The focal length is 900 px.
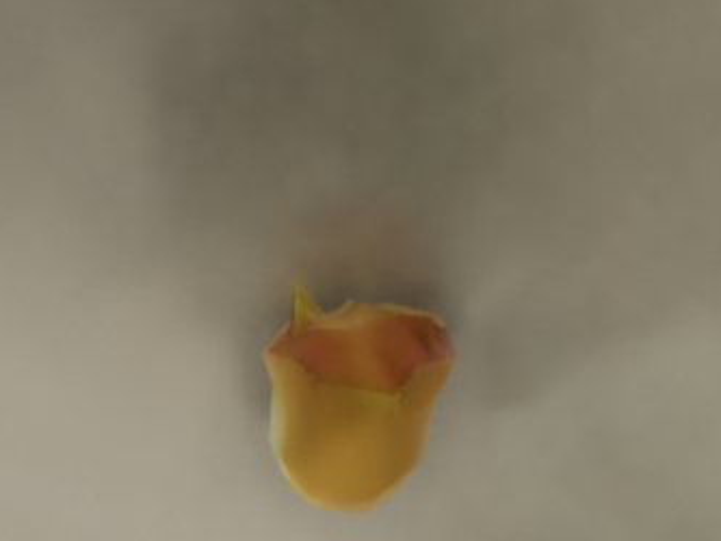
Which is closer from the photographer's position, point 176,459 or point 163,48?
point 163,48

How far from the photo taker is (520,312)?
0.546 ft

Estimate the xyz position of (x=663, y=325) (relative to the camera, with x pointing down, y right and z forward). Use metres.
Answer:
(0.010, 0.055, 0.170)

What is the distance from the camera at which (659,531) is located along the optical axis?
0.201 m

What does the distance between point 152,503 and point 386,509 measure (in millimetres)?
50

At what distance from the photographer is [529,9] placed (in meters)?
0.137

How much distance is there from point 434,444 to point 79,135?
0.301 feet

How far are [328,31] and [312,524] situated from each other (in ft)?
0.352

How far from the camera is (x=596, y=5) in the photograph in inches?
5.41

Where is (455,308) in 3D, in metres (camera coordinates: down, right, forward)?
(0.007, 0.017, 0.165)

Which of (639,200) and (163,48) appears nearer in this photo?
(163,48)

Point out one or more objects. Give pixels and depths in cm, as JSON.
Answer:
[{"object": "dumpling", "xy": [354, 360], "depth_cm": 14.5}]

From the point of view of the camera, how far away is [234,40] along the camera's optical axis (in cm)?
13.6

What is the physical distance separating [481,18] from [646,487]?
4.28 inches

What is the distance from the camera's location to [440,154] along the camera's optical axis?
148 millimetres

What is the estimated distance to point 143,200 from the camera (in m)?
0.149

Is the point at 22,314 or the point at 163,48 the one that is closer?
the point at 163,48

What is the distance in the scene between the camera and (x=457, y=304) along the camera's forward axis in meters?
0.164
